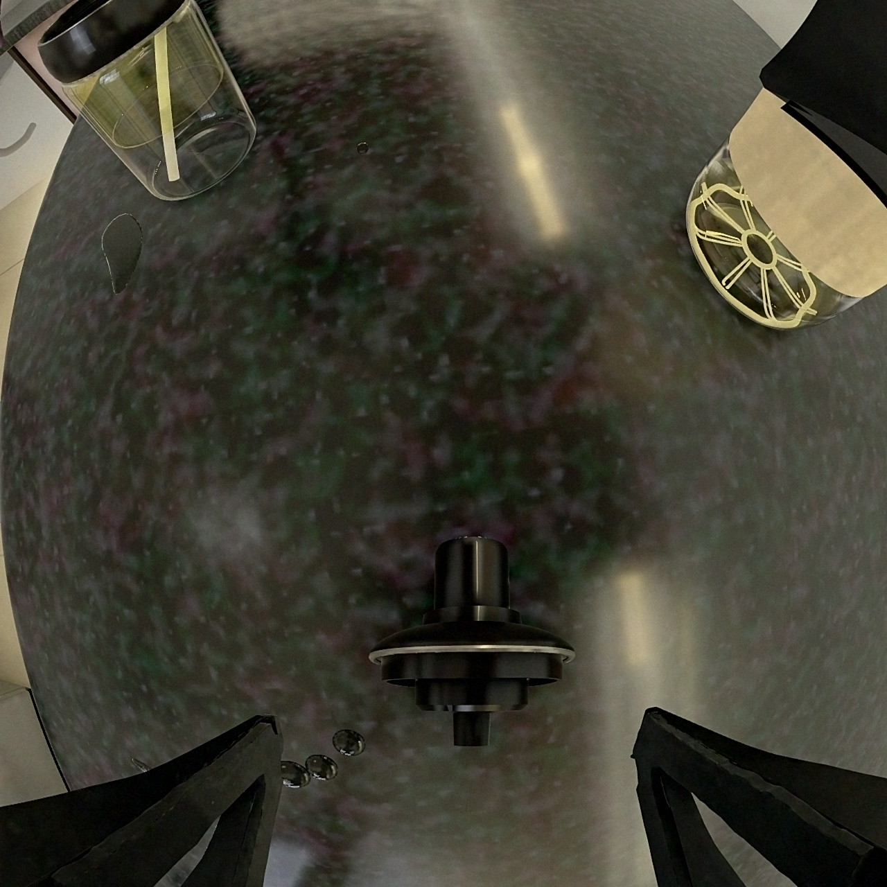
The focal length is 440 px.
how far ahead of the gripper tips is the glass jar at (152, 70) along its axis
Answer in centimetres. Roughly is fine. 4 centimetres.
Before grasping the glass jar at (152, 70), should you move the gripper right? Nope.
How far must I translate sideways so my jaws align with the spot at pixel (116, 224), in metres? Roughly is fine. Left: 0.17 metres.
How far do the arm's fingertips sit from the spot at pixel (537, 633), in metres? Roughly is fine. 0.03 metres.
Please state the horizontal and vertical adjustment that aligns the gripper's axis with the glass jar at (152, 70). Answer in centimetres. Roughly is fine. Left: 10 centimetres; up: 19 centimetres.
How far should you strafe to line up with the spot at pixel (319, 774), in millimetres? Left: 50 millimetres.
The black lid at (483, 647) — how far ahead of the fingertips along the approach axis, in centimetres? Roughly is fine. 1 centimetre.
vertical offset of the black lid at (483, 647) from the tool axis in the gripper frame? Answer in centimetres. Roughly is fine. Up: 2 centimetres.
